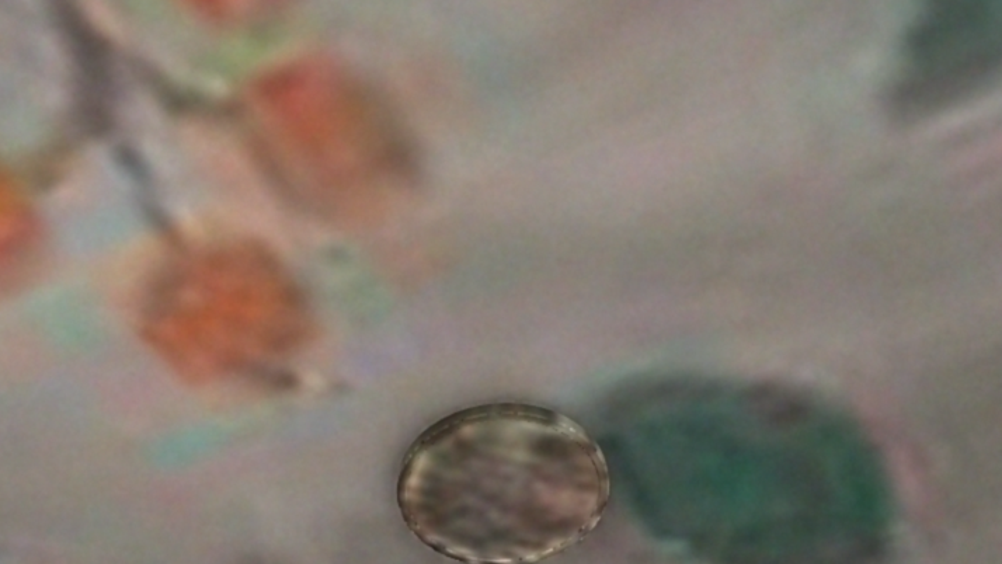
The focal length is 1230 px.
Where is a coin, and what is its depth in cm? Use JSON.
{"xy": [473, 458], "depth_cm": 14.2}
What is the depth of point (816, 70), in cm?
11.5
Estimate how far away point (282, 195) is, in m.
0.124
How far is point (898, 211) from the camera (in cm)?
12.4
